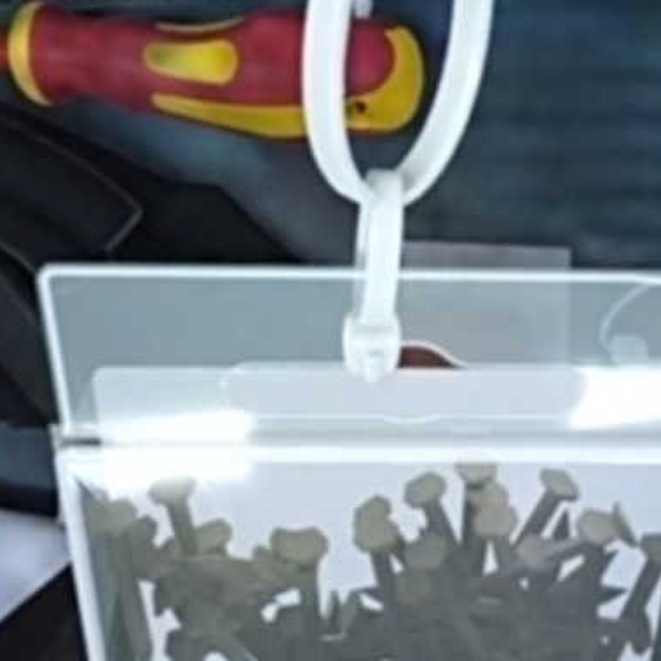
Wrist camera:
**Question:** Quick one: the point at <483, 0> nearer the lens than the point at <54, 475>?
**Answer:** Yes.

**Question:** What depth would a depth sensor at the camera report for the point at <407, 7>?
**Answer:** 8.7 inches from the camera.

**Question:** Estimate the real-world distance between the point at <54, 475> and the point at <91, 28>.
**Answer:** About 4.9 inches.

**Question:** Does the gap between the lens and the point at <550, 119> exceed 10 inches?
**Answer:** No.

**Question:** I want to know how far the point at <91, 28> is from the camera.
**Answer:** Depth: 8.4 inches.

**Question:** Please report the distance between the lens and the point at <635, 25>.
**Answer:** Estimated at 8.3 inches.

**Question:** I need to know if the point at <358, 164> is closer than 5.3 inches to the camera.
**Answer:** No.

